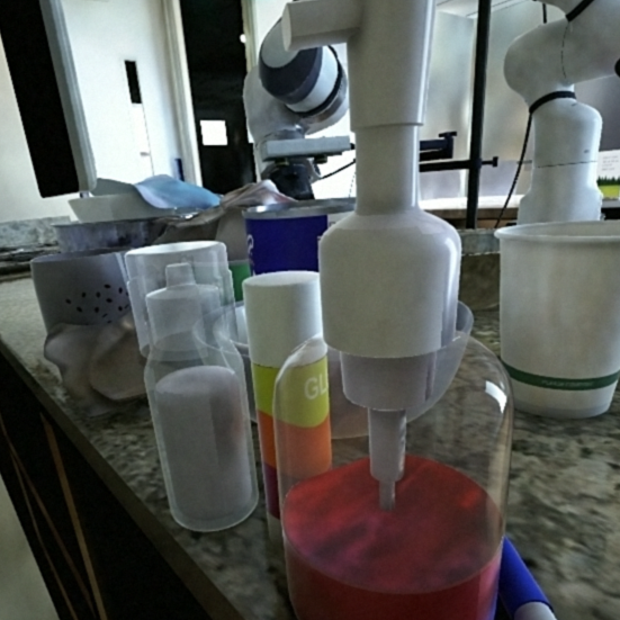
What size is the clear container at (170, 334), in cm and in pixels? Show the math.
Actual size ≈ 12.5 cm
Opposite edges: (174, 243), (213, 530)
Apparent size = √((213 - 174)² + (530 - 243)²) = 290 px
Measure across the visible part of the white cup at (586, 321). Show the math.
Actual size ≈ 12.8 cm
Opposite edges: (584, 220), (589, 417)
Apparent size = √((589 - 584)² + (417 - 220)²) = 197 px
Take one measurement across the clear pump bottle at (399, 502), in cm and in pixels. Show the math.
Actual size ≈ 6.5 cm
Opposite edges: (280, 506), (507, 500)
Apparent size = √((507 - 280)² + (506 - 500)²) = 227 px
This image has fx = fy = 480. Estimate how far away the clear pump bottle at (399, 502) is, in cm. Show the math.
Depth = focal length × actual size / apparent size = 480 × 6.5 / 227 = 13.7 cm
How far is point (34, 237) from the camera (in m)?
2.255
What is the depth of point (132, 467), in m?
0.277
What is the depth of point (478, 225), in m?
2.013
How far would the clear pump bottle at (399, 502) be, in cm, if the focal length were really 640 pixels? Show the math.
Depth = focal length × actual size / apparent size = 640 × 6.5 / 227 = 18.3 cm
